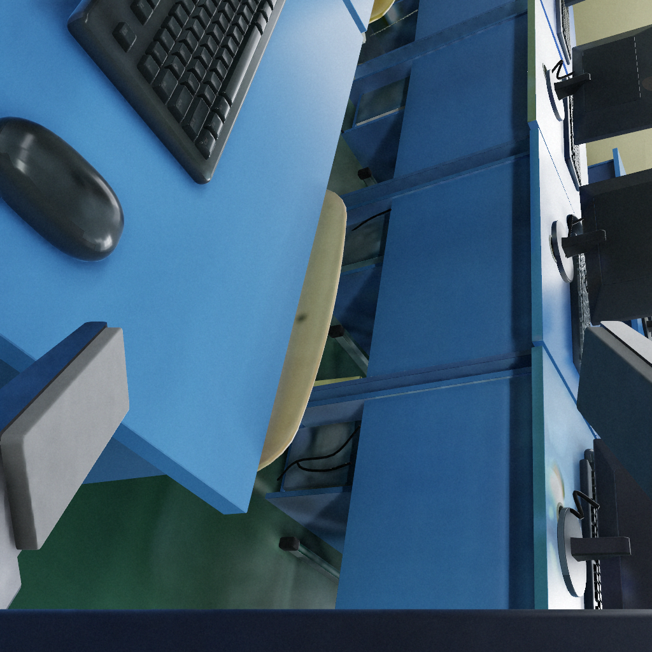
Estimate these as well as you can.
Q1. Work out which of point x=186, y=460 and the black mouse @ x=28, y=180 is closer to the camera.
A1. I'd say the black mouse @ x=28, y=180.

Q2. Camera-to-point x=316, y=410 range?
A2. Maybe 1.882 m.

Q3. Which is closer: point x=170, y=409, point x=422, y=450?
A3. Should be point x=170, y=409.

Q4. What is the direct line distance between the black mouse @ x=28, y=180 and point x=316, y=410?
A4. I get 1.493 m.

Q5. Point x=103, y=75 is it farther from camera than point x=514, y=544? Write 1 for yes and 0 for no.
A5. 0

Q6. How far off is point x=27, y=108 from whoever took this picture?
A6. That's 0.471 m.

